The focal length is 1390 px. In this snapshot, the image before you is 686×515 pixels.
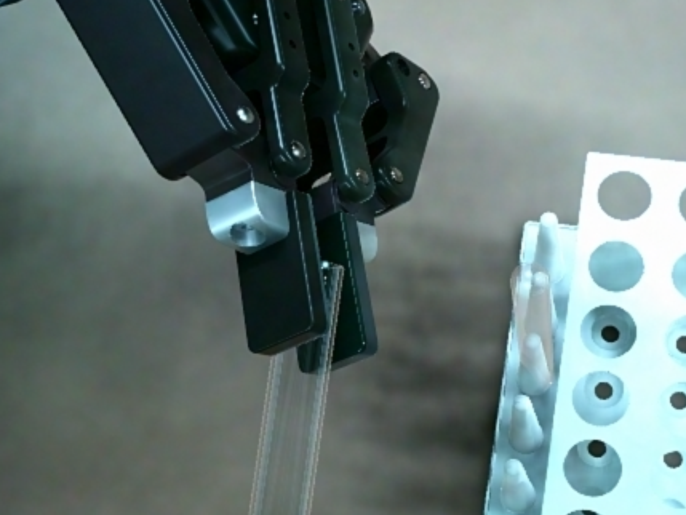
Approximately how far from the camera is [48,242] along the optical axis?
740 mm

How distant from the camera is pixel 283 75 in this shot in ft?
1.168

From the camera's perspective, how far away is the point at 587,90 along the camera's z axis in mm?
723

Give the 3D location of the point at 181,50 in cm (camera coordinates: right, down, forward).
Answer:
(-3.9, -5.0, 33.3)

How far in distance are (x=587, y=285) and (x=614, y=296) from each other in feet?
0.040

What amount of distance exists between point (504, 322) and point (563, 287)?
0.111 feet

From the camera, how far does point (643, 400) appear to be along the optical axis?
56.6 cm

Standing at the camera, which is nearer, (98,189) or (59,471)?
(59,471)

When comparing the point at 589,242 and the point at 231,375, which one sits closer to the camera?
the point at 589,242

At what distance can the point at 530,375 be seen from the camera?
0.640 meters

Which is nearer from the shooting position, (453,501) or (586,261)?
(586,261)

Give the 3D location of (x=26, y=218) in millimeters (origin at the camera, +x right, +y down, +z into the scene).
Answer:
(-169, -21, 746)

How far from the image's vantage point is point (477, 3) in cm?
75.0

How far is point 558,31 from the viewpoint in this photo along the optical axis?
2.418ft

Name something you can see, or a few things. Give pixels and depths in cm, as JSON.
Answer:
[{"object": "white test tube rack", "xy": [646, 263], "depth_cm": 58.6}]

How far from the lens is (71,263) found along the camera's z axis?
733 mm

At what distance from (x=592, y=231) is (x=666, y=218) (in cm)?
3.2

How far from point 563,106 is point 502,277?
99 millimetres
